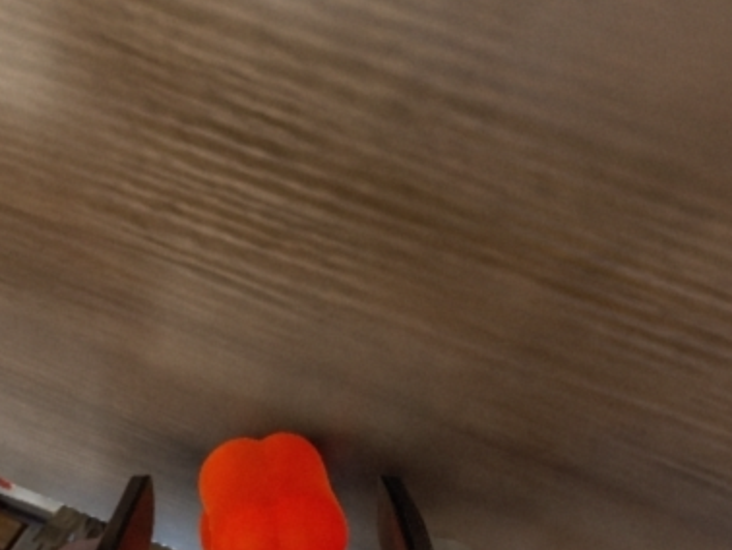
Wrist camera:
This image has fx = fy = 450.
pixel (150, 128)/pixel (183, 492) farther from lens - Pixel (183, 492).
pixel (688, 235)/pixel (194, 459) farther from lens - Pixel (194, 459).
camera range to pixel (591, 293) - 12.4 cm.
